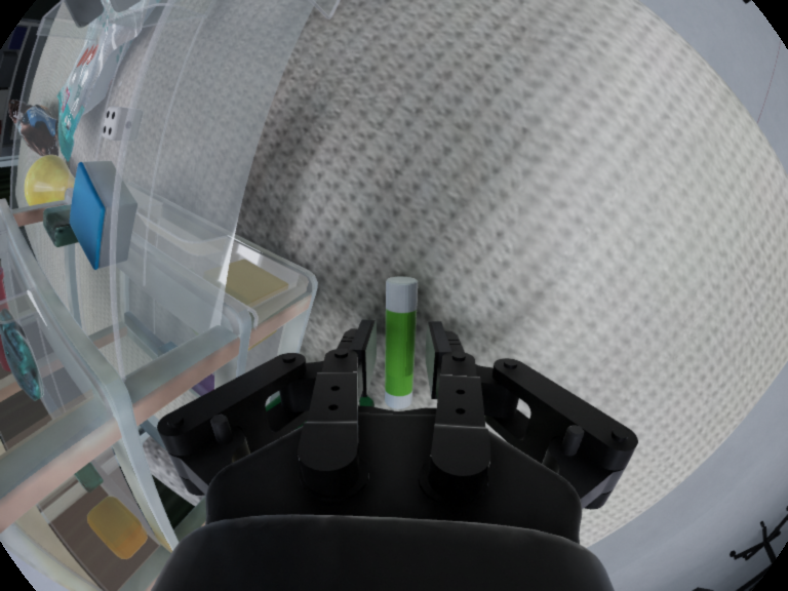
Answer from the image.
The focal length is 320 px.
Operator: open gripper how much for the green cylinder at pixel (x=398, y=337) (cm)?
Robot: 1.5 centimeters
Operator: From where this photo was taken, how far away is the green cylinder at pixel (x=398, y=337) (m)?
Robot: 0.156 meters
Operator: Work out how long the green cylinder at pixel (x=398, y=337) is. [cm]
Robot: 5.2 centimeters
